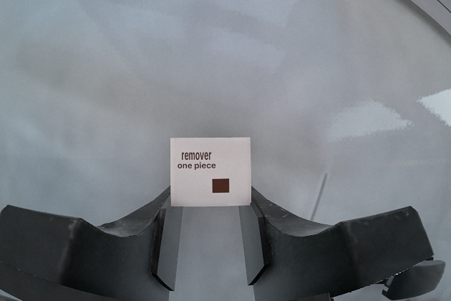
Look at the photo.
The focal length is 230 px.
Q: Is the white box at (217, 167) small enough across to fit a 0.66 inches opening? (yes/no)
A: no
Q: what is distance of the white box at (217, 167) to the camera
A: about 4 inches
